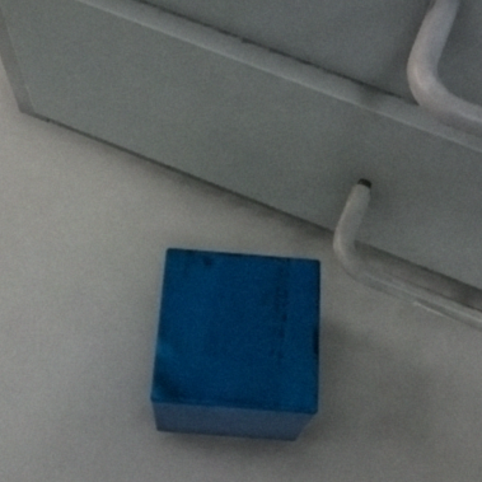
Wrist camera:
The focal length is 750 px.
Quick one: is the blue block near 225,323 under 1in wide?
No.
camera to the blue block near 225,323 distance pls
Tell me briefly.
The camera sees the blue block near 225,323 at a depth of 8.7in.
